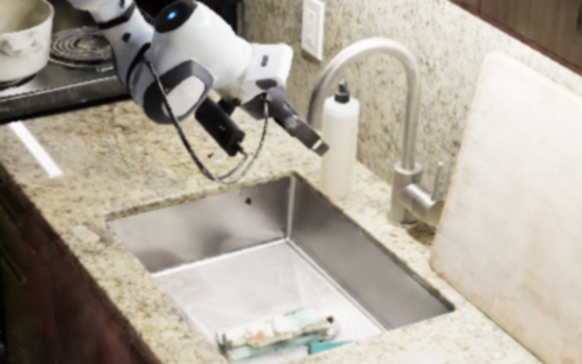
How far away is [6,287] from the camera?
277.7 cm

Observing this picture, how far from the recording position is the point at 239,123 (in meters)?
2.693

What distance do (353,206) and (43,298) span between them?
620 mm

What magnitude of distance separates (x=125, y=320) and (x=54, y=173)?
48.8 cm

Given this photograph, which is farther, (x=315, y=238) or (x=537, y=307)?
(x=315, y=238)

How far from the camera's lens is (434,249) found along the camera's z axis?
223.2 cm

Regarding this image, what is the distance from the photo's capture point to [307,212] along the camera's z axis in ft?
8.300

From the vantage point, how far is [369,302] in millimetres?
2389

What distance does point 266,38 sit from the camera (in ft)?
9.156

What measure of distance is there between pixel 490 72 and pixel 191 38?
47.4 cm

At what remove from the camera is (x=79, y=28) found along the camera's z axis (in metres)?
2.967

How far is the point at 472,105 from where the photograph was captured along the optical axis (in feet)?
7.019

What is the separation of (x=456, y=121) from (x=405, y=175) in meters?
0.129

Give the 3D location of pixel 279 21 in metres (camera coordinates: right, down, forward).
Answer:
(-0.022, -0.320, 2.725)

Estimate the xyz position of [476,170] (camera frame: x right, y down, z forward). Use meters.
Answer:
(0.288, -0.017, 2.137)

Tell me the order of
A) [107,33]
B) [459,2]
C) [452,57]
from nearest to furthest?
[459,2] < [107,33] < [452,57]

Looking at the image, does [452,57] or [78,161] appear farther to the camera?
[78,161]
